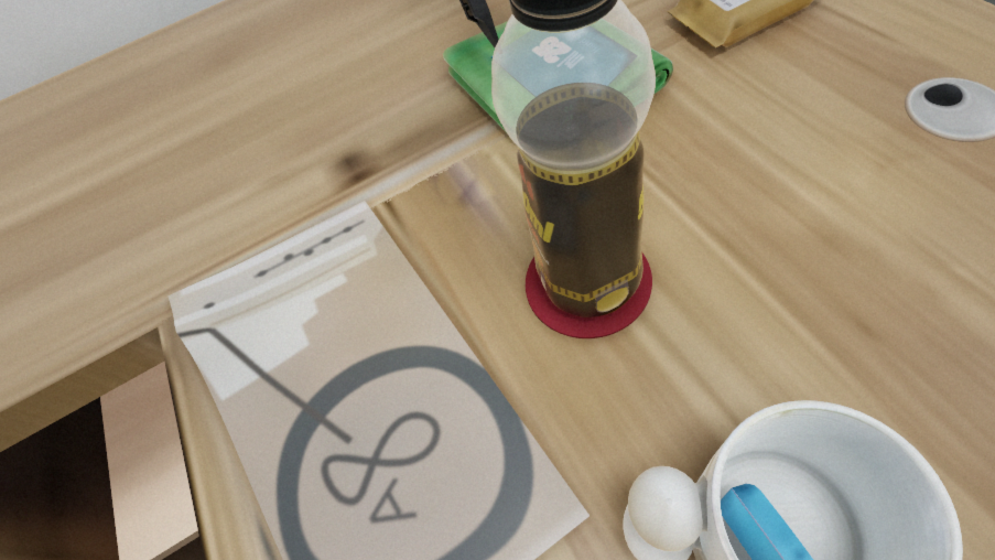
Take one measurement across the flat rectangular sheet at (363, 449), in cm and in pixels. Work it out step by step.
Physical size ~ 16.7 cm
Edges: (257, 501), (496, 385)
Size in the image = sqrt((496 - 257)**2 + (501 - 385)**2) = 266 px
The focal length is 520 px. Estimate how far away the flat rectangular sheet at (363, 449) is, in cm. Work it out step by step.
Depth = focal length * physical size / size in the image = 520 * 16.7 / 266 = 32.6 cm
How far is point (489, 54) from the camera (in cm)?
48.6
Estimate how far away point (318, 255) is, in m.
0.428
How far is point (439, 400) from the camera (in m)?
0.348
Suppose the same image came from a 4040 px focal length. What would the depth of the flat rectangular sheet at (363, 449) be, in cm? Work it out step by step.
Depth = focal length * physical size / size in the image = 4040 * 16.7 / 266 = 253.6 cm
